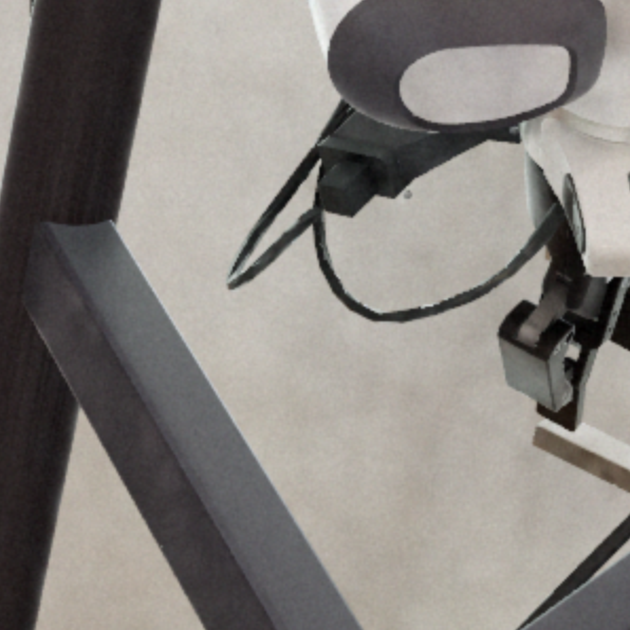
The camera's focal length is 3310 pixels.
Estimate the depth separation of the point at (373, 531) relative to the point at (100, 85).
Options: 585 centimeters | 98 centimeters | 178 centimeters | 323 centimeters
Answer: 98 centimeters
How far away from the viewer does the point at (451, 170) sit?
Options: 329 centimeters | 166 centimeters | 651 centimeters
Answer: 166 centimeters
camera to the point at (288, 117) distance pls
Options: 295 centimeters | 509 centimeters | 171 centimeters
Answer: 171 centimeters
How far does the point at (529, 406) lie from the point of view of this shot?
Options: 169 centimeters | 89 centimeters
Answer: 169 centimeters
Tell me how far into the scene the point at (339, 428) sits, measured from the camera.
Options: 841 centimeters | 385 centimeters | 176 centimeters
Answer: 176 centimeters
